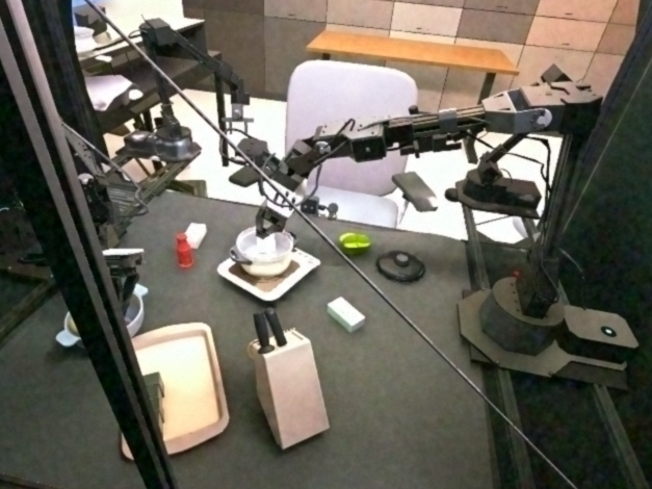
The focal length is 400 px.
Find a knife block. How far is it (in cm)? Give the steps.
Location: (295, 362)
Opposite edges: (279, 347), (300, 442)
Span in pixels = √((300 − 279)² + (442 − 347)²) = 97 px
Actual span ≈ 14.0 cm
Depth = focal length × actual span / span in pixels = 400 × 14.0 / 97 = 57.7 cm
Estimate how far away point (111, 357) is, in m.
0.269
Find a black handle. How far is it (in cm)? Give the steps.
Location: (259, 330)
Opposite edges: (260, 311), (266, 353)
Span in pixels = √((266 − 260)² + (353 − 311)²) = 42 px
Actual span ≈ 5.8 cm
Depth = focal length × actual span / span in pixels = 400 × 5.8 / 42 = 55.2 cm
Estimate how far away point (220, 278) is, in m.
0.854
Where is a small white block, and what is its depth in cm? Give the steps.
Location: (345, 313)
Opposite edges: (332, 301), (359, 326)
Span in pixels = √((359 − 332)² + (326 − 301)²) = 37 px
Actual span ≈ 7.3 cm
Depth = focal length × actual span / span in pixels = 400 × 7.3 / 37 = 78.9 cm
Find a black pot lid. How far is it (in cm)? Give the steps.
Location: (394, 264)
Opposite edges: (375, 266), (425, 266)
Span in pixels = 425 − 375 = 50 px
Actual span ≈ 11.3 cm
Depth = focal length × actual span / span in pixels = 400 × 11.3 / 50 = 90.4 cm
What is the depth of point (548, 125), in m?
0.509
